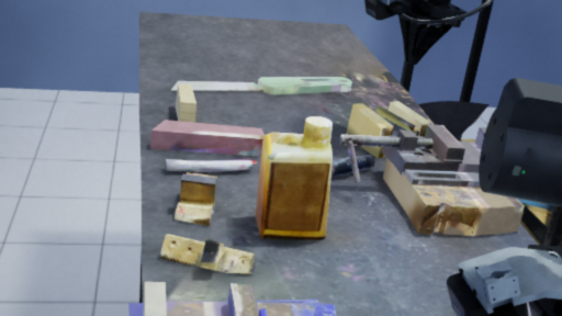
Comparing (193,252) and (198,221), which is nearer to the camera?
(193,252)

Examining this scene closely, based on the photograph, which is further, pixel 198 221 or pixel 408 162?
pixel 408 162

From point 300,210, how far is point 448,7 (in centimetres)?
40.4

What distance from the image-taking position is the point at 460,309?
1.578 ft

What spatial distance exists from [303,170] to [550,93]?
1.417ft

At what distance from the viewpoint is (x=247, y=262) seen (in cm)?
80.5

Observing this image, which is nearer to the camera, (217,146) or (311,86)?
(217,146)

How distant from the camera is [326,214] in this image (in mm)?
878

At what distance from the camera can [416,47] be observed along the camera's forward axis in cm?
113.3

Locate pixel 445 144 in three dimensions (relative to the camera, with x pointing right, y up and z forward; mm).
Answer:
(222, 19, 990)

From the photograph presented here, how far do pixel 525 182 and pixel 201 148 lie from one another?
0.690m

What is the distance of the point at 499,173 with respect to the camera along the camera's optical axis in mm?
438

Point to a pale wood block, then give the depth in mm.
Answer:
(186,114), 1141 mm

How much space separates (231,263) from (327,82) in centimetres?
64.8

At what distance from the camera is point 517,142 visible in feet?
1.423

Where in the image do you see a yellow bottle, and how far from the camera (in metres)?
(293, 187), 0.854 metres

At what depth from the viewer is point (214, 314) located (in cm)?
69.9

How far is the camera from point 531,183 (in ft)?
1.442

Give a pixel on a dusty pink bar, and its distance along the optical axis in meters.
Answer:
(189, 142), 1.071 meters

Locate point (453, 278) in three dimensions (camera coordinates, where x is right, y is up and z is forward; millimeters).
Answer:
(118, -82, 500)

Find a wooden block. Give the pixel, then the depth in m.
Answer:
[209,250], 0.786 m

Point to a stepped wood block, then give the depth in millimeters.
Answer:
[192,205], 910 millimeters
